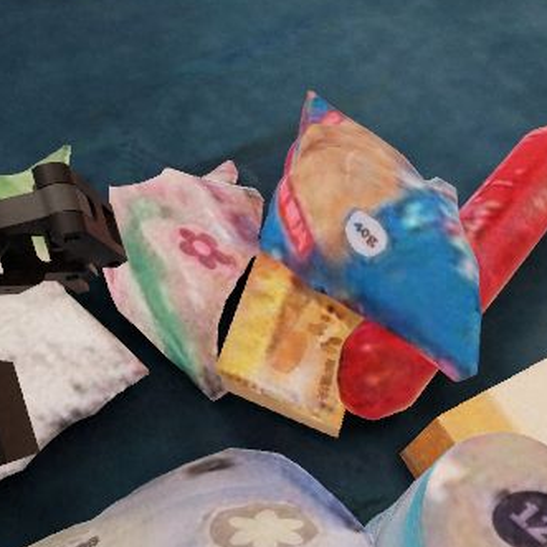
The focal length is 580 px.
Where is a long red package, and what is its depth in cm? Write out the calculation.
Pixel: (519, 209)
Endpoints: (482, 185), (544, 232)
Span in pixels = sqrt((544 - 482)^2 + (232 - 185)^2) = 78 px
True span: about 4.5 cm
Distance = focal length * true span / span in pixels = 580 * 4.5 / 78 = 33.5 cm
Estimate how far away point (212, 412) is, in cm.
29.8
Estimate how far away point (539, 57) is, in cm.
44.3
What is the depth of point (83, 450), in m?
0.283
